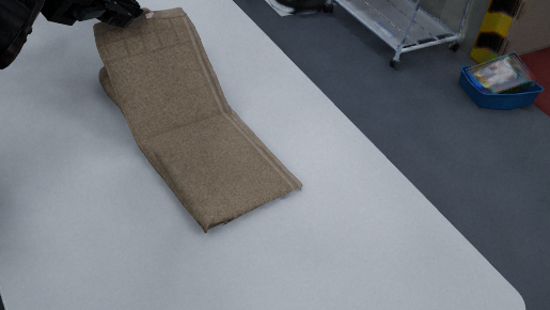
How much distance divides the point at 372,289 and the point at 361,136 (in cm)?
31.5

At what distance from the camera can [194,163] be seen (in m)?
0.910

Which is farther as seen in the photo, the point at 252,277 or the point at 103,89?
the point at 103,89

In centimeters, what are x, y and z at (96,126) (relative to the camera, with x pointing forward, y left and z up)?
(97.5, 28.8, 4.6)

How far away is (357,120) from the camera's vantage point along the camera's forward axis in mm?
2344

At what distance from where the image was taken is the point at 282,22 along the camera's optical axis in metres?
2.844

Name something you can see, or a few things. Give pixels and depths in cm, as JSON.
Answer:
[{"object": "tan towel", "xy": [190, 120], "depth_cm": 97.1}, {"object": "rack", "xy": [389, 30], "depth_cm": 273.7}, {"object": "blue bin", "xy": [469, 87], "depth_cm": 251.6}, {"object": "container", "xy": [514, 86], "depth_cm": 247.5}]

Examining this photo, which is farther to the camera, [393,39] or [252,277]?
[393,39]

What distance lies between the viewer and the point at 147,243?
81.1cm

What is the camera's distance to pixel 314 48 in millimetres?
2704

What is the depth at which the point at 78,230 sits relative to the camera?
32.16 inches

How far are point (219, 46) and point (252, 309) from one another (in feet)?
1.978

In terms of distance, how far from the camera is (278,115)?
1.040 meters

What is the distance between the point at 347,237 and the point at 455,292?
164mm

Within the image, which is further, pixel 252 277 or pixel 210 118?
pixel 210 118

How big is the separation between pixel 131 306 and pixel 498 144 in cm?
191.7

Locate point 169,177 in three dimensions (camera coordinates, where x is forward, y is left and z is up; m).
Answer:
(0.891, 0.157, -0.034)

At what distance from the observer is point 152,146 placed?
3.031ft
